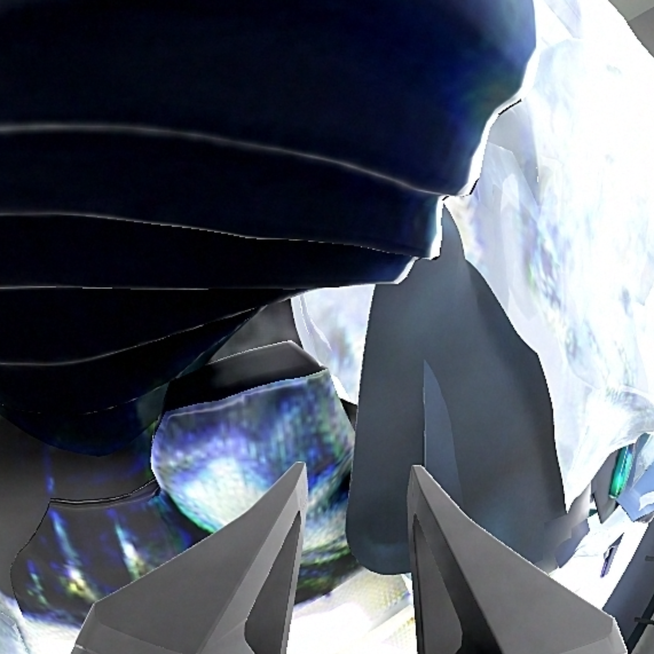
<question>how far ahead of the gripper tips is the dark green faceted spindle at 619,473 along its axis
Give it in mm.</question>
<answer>79 millimeters.</answer>
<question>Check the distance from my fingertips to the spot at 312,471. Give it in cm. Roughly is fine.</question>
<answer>2 centimeters.</answer>
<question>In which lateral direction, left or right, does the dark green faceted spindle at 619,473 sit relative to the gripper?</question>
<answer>Right.</answer>
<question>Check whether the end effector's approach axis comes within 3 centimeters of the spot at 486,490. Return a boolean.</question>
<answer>False</answer>
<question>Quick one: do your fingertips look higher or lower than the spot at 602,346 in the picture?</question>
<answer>Lower.</answer>
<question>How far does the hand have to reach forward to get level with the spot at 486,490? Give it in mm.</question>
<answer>23 millimeters.</answer>
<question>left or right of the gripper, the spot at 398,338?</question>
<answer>Right.</answer>
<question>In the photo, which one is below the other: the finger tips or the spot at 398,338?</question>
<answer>The finger tips.</answer>
